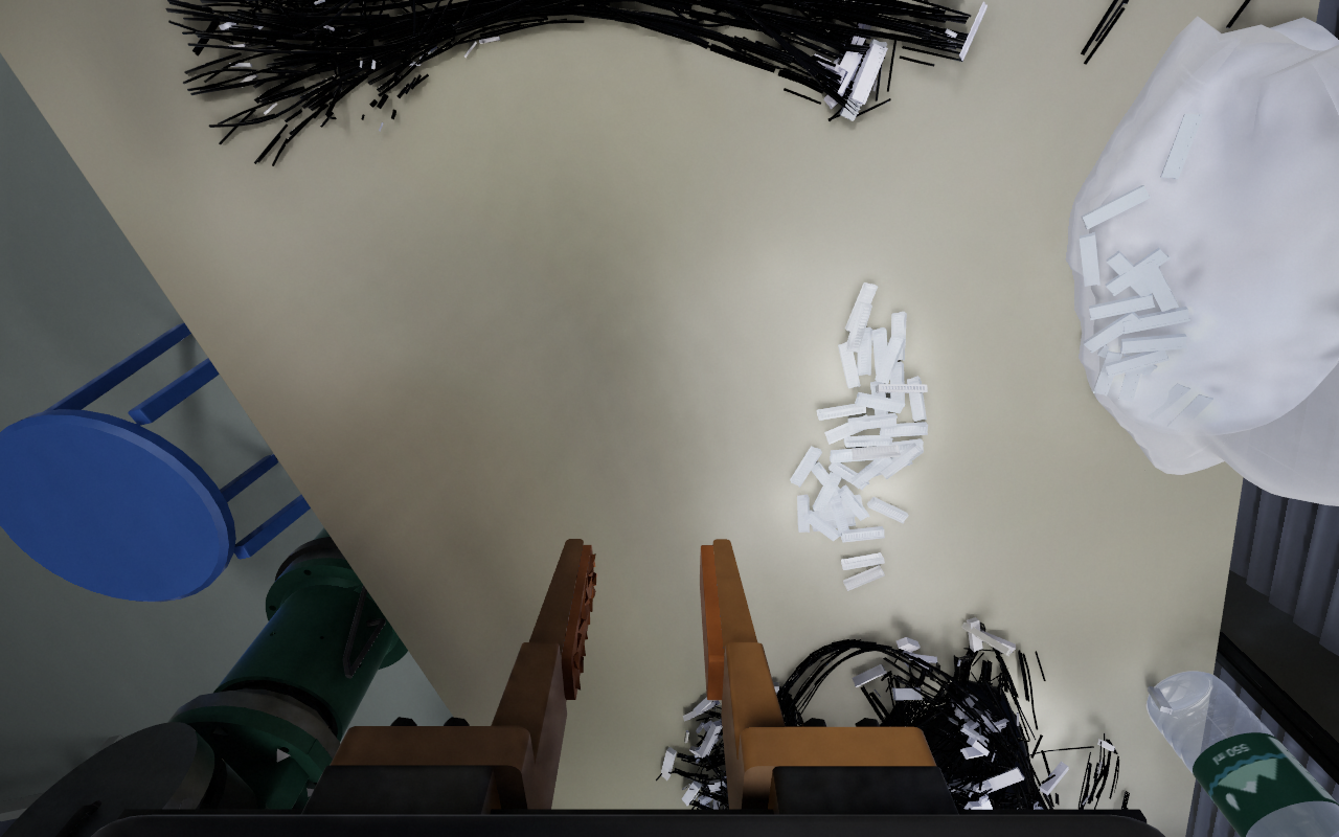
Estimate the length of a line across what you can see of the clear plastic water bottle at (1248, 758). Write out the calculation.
Physical size ≈ 6.7 cm
Opposite edges: (1209, 796), (1274, 735)
Apparent size = sqrt((1274 - 1209)^2 + (796 - 735)^2) = 89 px
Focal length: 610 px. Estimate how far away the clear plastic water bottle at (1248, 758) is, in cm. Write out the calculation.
Distance from the camera = focal length * physical size / apparent size = 610 * 6.7 / 89 = 45.9 cm
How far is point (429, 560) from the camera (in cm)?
46.8
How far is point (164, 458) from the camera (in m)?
0.75
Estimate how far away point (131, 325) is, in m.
1.16
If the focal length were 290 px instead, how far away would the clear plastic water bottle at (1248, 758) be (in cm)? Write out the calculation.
Distance from the camera = focal length * physical size / apparent size = 290 * 6.7 / 89 = 21.8 cm
